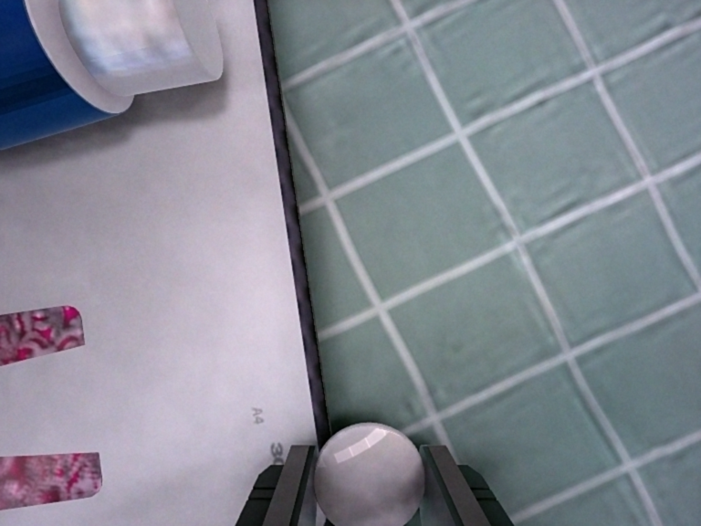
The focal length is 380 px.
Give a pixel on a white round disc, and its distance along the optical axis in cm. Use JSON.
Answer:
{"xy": [381, 462], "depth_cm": 9.7}

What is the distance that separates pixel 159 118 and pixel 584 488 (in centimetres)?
17.1

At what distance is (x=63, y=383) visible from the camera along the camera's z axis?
113mm

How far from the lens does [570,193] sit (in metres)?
0.119

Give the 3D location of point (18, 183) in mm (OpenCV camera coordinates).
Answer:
(-100, -24, 114)

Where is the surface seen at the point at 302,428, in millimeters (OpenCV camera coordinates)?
(-14, 49, 111)

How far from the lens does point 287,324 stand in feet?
0.368

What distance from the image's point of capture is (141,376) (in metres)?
0.112

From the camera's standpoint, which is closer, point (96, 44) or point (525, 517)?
point (96, 44)

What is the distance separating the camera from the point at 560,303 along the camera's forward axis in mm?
118

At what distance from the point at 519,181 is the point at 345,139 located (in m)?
0.056

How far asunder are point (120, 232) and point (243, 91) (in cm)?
5.6

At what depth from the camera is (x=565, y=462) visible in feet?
0.384

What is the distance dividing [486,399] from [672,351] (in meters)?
0.059

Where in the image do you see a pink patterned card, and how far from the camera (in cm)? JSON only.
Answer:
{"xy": [77, 476], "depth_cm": 11.2}

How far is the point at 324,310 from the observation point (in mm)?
119

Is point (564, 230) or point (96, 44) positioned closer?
point (96, 44)

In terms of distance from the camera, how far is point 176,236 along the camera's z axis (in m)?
0.113
